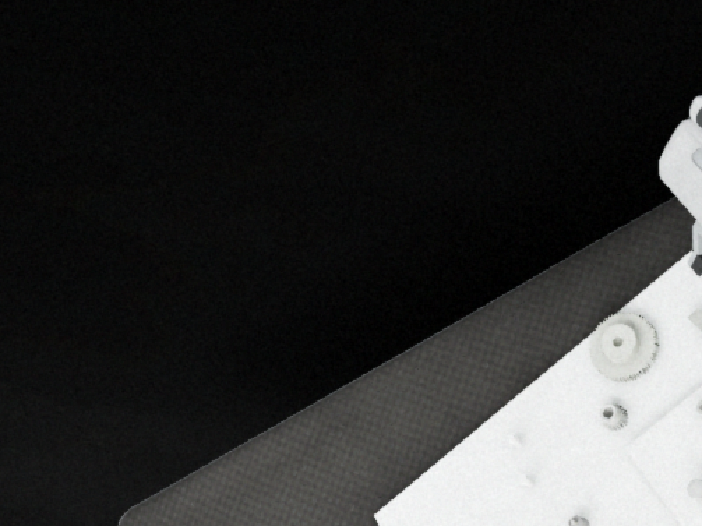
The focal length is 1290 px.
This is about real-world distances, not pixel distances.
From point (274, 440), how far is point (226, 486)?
0.069 m

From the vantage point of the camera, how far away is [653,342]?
3.646 ft

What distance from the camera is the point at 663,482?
1.058 m

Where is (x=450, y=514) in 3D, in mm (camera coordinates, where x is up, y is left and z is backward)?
(-228, -90, -1167)

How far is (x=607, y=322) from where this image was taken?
1141 mm

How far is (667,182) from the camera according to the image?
105.2cm

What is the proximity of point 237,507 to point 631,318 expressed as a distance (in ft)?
1.459

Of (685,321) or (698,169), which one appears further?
(685,321)

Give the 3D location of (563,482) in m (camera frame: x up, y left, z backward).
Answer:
(-0.192, -0.186, -1.120)

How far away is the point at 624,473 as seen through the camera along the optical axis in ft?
3.587

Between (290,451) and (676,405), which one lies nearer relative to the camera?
(676,405)

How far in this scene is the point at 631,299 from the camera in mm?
1154

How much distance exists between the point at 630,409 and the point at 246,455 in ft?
1.345

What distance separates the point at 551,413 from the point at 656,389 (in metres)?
0.099

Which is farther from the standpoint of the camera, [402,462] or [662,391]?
[402,462]

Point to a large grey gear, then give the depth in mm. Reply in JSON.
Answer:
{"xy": [614, 346], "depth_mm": 1118}

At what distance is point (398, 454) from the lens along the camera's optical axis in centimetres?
122.6

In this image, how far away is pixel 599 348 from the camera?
3.730 ft
